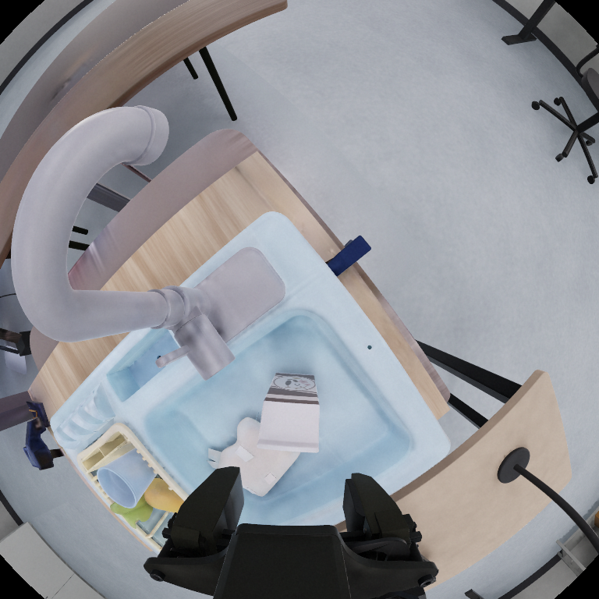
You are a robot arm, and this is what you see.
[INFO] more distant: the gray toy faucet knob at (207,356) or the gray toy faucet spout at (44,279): The gray toy faucet knob
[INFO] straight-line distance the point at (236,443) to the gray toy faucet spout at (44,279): 25cm
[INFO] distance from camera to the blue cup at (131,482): 17cm
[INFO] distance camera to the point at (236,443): 25cm
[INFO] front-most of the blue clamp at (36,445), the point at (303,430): The point at (303,430)
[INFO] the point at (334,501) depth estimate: 20cm
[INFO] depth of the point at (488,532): 30cm
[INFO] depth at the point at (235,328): 19cm
